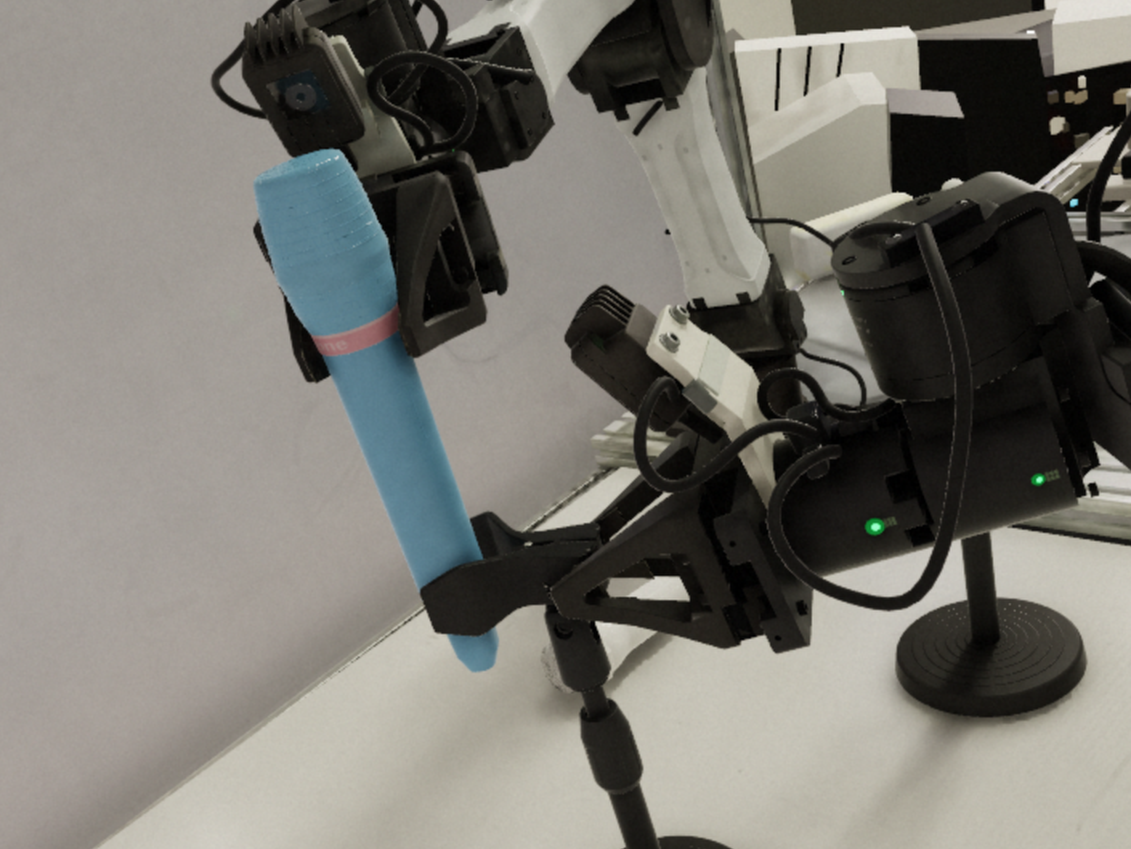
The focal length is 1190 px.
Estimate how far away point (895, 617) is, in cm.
82.2
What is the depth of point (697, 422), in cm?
46.3
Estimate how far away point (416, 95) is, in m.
0.607
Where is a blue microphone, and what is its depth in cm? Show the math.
Location: (340, 315)
Opposite edges: (287, 161), (469, 561)
Apparent span = √((469 − 287)² + (561 − 161)²) = 439 px
Actual span ≈ 17.9 cm
Distance from the camera = focal length × actual span / apparent span = 1190 × 17.9 / 439 = 48.5 cm
